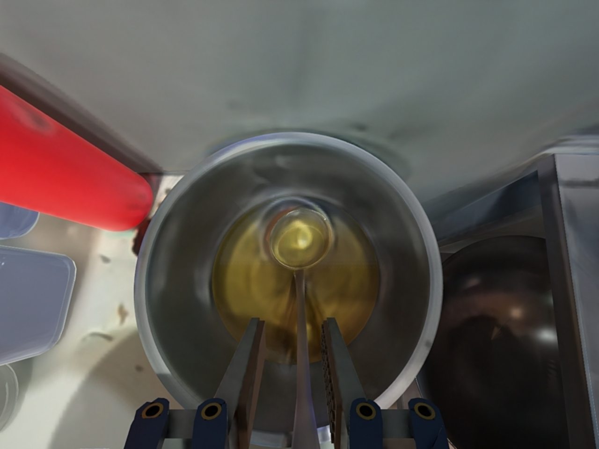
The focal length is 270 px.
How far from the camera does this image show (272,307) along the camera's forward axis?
8.69 inches

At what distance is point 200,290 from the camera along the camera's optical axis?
0.709ft

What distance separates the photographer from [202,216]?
0.208 m

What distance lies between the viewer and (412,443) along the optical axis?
82 mm

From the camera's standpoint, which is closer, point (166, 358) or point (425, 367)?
point (166, 358)

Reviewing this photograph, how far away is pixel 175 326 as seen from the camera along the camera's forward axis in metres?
0.182

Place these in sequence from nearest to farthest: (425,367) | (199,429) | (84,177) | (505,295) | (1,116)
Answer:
1. (199,429)
2. (1,116)
3. (84,177)
4. (425,367)
5. (505,295)

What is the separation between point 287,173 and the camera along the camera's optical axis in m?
0.215

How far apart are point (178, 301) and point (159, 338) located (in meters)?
0.030

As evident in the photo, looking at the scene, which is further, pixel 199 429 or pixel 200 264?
pixel 200 264

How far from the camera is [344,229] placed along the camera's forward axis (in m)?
0.230

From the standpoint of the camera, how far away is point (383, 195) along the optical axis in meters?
0.186

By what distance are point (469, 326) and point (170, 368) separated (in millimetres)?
696

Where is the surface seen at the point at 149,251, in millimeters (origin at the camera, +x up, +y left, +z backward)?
(-18, 96, -175)

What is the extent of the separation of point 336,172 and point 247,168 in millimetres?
66

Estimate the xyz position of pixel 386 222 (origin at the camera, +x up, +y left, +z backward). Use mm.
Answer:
(1, -63, -199)

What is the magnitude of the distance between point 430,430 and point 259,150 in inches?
6.70
